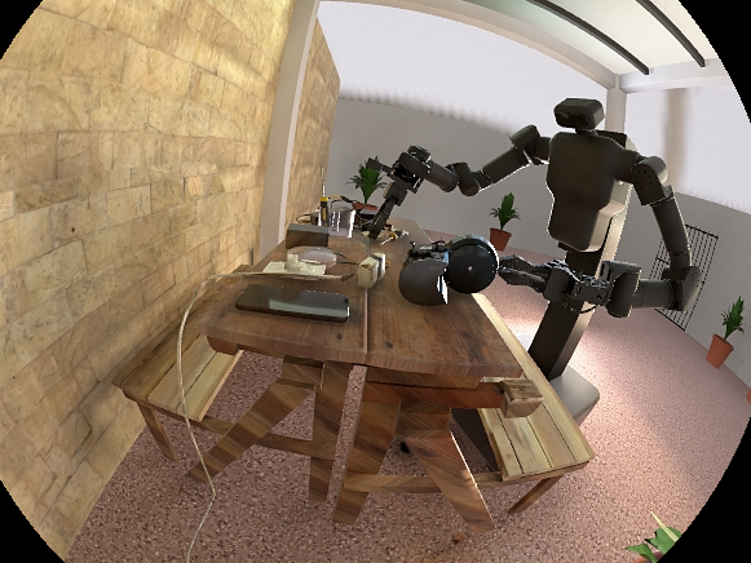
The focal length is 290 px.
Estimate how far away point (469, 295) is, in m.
0.596
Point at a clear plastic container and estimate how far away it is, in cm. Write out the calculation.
Position in the image: (330, 218)
Opposite edges: (318, 218), (352, 224)
Size in pixels = √((352 - 318)² + (224 - 218)²) = 35 px
Real size ≈ 10.6 cm
Distance from the camera = focal length × real size / size in pixels = 290 × 10.6 / 35 = 87.8 cm
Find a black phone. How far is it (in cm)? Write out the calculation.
Position in the image: (265, 295)
Opposite edges: (239, 296), (348, 309)
Size in pixels = √((348 - 239)² + (309 - 296)²) = 110 px
Real size ≈ 17.3 cm
Distance from the camera = focal length × real size / size in pixels = 290 × 17.3 / 110 = 45.6 cm
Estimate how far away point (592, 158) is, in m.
0.590
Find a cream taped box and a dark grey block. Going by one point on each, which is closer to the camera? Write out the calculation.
Cream taped box: pixel (374, 267), depth ≈ 53.0 cm
Dark grey block: pixel (299, 233), depth ≈ 68.4 cm
Compare the depths: 53.0 < 68.4
Closer: cream taped box
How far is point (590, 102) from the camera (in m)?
0.535
